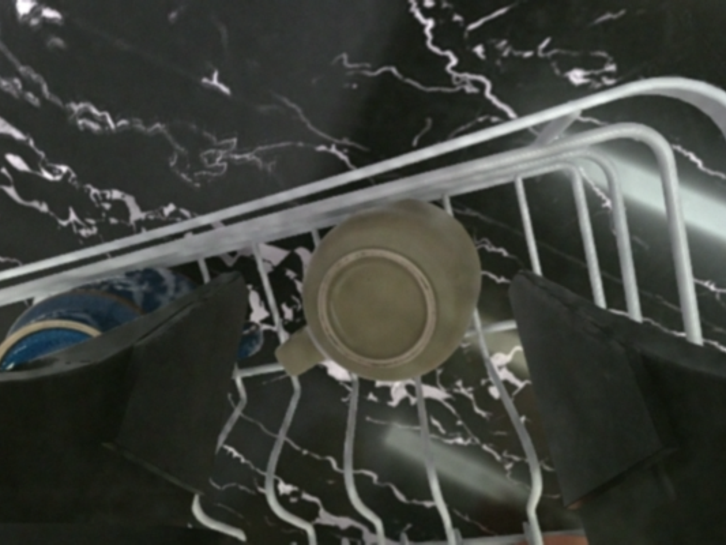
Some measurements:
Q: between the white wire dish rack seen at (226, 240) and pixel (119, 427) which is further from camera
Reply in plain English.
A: The white wire dish rack seen at (226, 240) is the farther one.
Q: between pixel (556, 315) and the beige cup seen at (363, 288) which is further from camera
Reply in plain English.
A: The beige cup seen at (363, 288) is the farther one.
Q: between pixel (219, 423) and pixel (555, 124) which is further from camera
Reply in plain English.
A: Pixel (219, 423) is the farther one.
